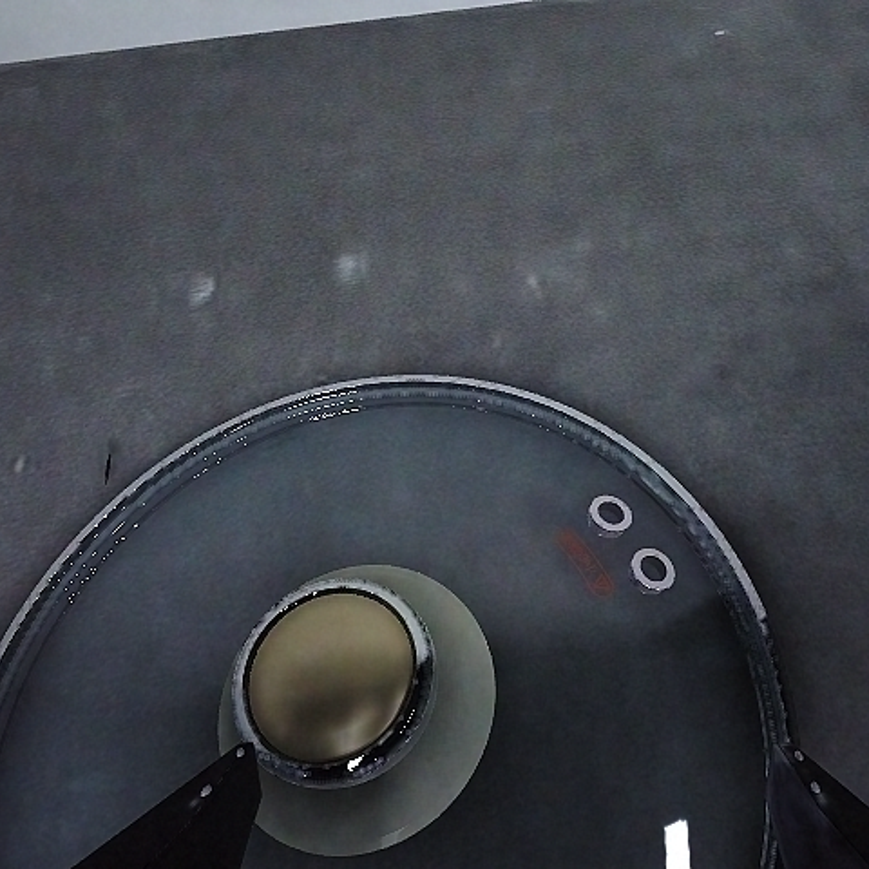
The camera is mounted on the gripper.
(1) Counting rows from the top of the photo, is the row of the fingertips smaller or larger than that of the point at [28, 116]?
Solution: Larger
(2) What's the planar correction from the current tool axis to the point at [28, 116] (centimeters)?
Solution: Left by 25.9 centimeters, up by 13.3 centimeters
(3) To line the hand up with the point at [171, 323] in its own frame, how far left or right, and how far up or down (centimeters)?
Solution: Left by 14.7 centimeters, up by 3.9 centimeters
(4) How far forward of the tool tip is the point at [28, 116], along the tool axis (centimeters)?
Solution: Approximately 31.0 centimeters
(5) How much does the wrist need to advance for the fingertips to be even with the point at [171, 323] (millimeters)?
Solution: Approximately 206 millimeters
